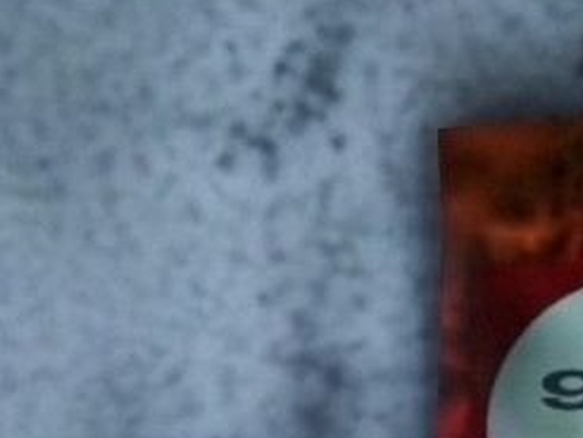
> What's the camera's distance to the red sachet at (x=550, y=317) in millimetres?
164 mm
> How far does the camera sit from the surface at (x=53, y=98) in millimetres?
164 mm
> I'd like the distance from the camera to the surface at (x=220, y=174). (Unit: millimetres)
167 mm
> Is the separation between the surface at (x=301, y=96) and the camera under 290 mm?
Yep
> what is distance of the surface at (x=541, y=220) to the camera
(Unit: millimetres)
162 mm
